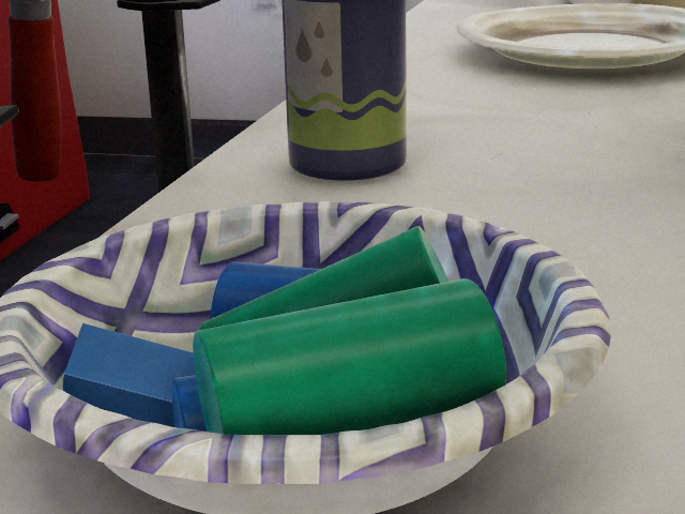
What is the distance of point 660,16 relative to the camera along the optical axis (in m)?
0.74

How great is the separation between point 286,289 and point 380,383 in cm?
6.1

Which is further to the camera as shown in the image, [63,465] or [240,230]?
[240,230]

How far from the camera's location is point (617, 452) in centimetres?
29.7

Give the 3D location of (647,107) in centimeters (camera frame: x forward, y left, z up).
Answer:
(59.5, -15.0, 7.3)

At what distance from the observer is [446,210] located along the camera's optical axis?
465 millimetres

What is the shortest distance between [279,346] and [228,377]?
0.01 m

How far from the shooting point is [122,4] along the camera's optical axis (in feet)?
1.75

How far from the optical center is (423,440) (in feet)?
0.77

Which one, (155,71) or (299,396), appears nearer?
(299,396)

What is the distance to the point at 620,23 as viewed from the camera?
75.5 centimetres

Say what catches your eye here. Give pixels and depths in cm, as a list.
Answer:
- plate (609,38): 73.8 cm
- purple container (325,67): 48.3 cm

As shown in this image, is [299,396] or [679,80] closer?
[299,396]

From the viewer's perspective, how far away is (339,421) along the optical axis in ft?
0.79

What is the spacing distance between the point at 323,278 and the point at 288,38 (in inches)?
8.75

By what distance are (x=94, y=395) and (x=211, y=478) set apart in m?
0.07

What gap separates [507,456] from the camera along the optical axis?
0.974ft

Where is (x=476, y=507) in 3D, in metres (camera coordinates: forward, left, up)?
(0.277, -0.031, -0.057)
